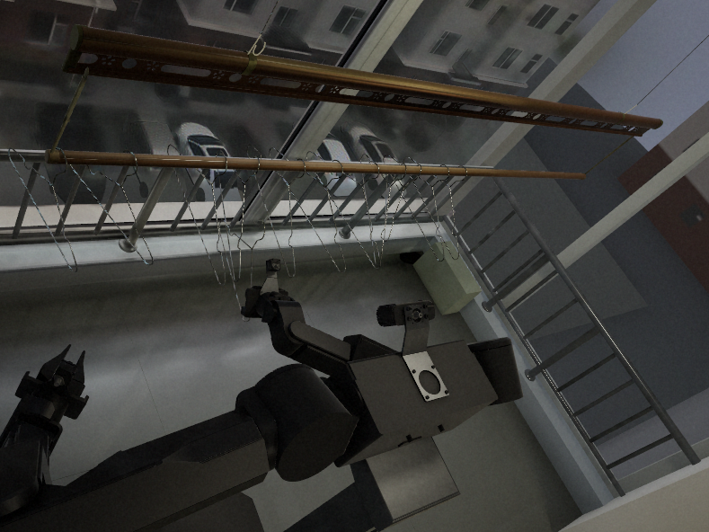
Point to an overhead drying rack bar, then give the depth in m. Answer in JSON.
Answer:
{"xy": [166, 48], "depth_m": 1.044}

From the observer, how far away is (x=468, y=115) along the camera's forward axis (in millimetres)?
1701

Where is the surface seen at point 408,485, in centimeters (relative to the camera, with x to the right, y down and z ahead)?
(8.1, 33.1, 98.1)

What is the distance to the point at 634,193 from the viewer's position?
9.187 feet

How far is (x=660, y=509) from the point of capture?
2480mm

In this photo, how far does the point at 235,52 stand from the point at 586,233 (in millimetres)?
2240

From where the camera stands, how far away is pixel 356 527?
100.2 centimetres

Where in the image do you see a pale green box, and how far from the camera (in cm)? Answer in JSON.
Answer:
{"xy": [459, 286], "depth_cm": 322.8}

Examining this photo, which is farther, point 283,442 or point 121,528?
point 283,442

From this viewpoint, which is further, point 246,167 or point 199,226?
point 199,226

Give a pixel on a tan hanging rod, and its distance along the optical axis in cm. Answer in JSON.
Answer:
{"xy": [458, 172], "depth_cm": 196.9}

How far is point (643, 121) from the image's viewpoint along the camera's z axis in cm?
225.7

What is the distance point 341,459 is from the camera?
922 mm

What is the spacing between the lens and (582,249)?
2994 millimetres

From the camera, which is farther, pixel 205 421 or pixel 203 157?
pixel 203 157

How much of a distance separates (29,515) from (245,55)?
0.816 metres

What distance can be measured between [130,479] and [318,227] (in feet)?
7.462

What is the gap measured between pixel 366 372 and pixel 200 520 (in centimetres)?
114.4

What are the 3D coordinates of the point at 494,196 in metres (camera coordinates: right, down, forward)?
(0.697, -0.346, 3.247)

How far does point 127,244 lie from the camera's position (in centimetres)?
234.4
